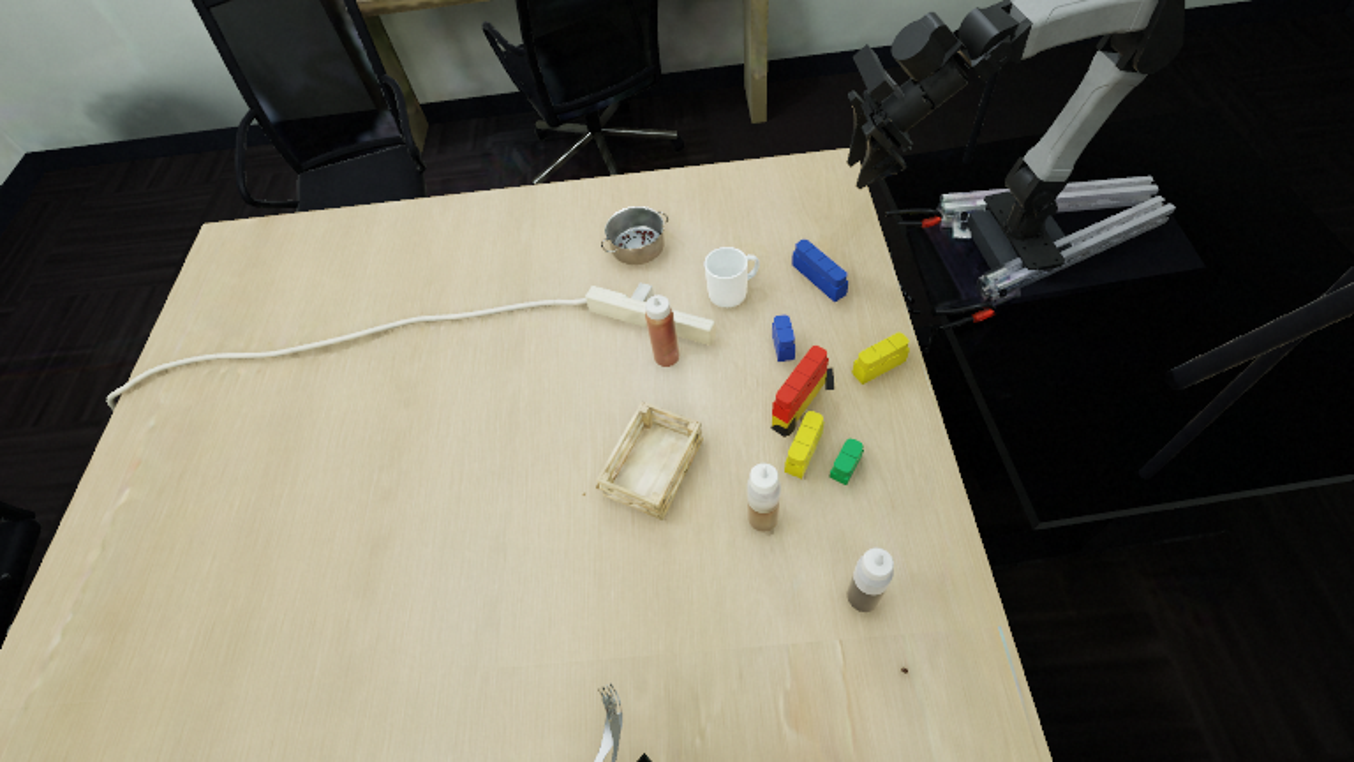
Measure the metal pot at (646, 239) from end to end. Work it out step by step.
Actual size ≈ 13.1 cm
Edges: (604, 231), (664, 239)
Apparent size = √((664 − 604)² + (239 − 231)²) = 61 px
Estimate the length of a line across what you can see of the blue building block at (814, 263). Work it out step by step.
Actual size ≈ 13.1 cm
Edges: (795, 247), (846, 292)
Apparent size = √((846 − 795)² + (292 − 247)²) = 68 px
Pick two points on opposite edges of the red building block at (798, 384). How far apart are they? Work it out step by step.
Actual size ≈ 13.9 cm
Edges: (775, 417), (825, 349)
Apparent size = √((825 − 775)² + (417 − 349)²) = 84 px
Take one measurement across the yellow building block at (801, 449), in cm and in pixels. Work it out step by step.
Actual size ≈ 10.8 cm
Edges: (791, 474), (818, 413)
Apparent size = √((818 − 791)² + (474 − 413)²) = 67 px
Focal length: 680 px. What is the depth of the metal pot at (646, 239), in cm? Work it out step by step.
Distance from the camera = focal length × actual size ÷ apparent size = 680 × 13.1 ÷ 61 = 146.0 cm
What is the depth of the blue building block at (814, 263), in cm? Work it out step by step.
Distance from the camera = focal length × actual size ÷ apparent size = 680 × 13.1 ÷ 68 = 131.0 cm
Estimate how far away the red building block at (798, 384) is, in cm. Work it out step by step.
Distance from the camera = focal length × actual size ÷ apparent size = 680 × 13.9 ÷ 84 = 112.5 cm
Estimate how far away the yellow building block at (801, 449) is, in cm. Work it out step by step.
Distance from the camera = focal length × actual size ÷ apparent size = 680 × 10.8 ÷ 67 = 109.6 cm
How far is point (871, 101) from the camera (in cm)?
98.5
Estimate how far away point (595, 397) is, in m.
1.23
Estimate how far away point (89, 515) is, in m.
1.19
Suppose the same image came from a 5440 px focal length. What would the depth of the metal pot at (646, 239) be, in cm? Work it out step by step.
Distance from the camera = focal length × actual size ÷ apparent size = 5440 × 13.1 ÷ 61 = 1168.3 cm
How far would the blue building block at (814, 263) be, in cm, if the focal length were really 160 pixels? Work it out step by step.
Distance from the camera = focal length × actual size ÷ apparent size = 160 × 13.1 ÷ 68 = 30.8 cm
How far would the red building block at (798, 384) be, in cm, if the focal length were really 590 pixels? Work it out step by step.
Distance from the camera = focal length × actual size ÷ apparent size = 590 × 13.9 ÷ 84 = 97.6 cm
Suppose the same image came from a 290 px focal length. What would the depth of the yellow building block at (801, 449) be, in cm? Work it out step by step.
Distance from the camera = focal length × actual size ÷ apparent size = 290 × 10.8 ÷ 67 = 46.7 cm
